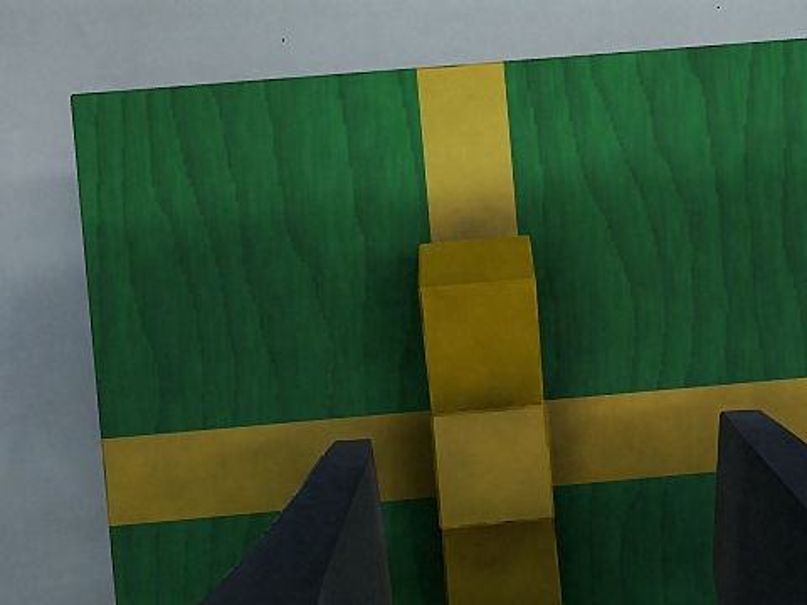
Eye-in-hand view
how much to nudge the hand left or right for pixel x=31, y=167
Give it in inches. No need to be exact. Probably 3 in to the left.
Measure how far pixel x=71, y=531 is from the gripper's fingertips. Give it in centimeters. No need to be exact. About 11 cm from pixel x=71, y=531.
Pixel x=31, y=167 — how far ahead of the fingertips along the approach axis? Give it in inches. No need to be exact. That'd be 4 in.
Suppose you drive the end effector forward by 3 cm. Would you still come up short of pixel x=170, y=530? No.
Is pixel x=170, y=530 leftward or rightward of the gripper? Confirmed: left.
